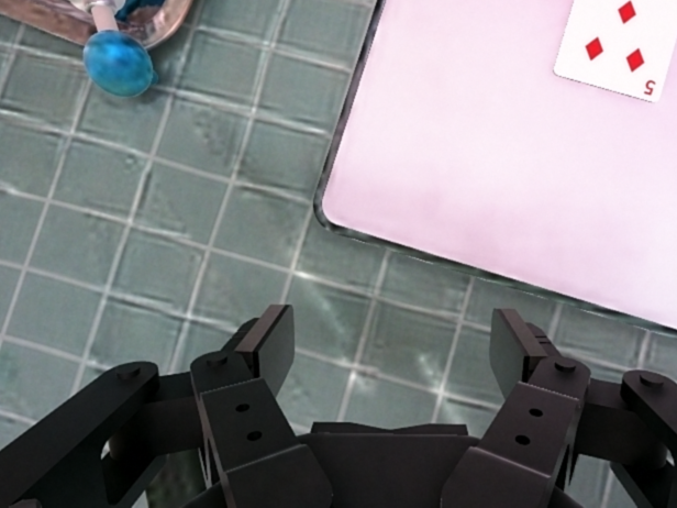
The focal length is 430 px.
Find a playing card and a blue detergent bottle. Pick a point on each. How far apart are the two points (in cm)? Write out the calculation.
Playing card: at (611, 19), depth: about 22.9 cm
Blue detergent bottle: at (113, 51), depth: about 19.9 cm
Offset in the image plane: about 24.5 cm
Depth offset = 22.9 - 19.9 = 3.0 cm
Total distance = sqrt(offset in the image plane^2 + depth offset^2) = sqrt(24.5^2 + 3.0^2) = 24.7 cm
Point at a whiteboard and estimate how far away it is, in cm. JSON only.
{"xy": [431, 95], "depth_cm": 23.1}
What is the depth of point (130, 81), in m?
0.206
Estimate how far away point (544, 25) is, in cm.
23.1
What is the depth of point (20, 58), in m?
0.244
